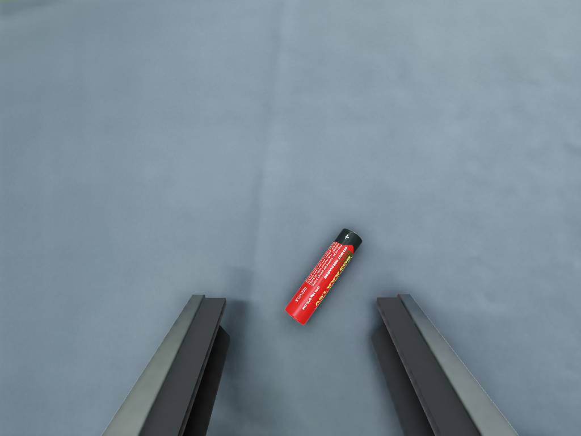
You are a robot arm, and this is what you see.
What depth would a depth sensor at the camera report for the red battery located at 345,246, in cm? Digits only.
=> 11.3
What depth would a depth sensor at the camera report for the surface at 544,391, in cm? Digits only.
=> 9.7
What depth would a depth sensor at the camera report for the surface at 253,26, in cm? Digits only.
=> 17.7
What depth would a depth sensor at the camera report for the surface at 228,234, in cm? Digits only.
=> 13.2
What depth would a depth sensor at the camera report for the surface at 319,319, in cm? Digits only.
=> 11.5
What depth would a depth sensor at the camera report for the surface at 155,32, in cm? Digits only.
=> 18.8
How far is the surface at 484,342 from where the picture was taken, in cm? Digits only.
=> 10.4
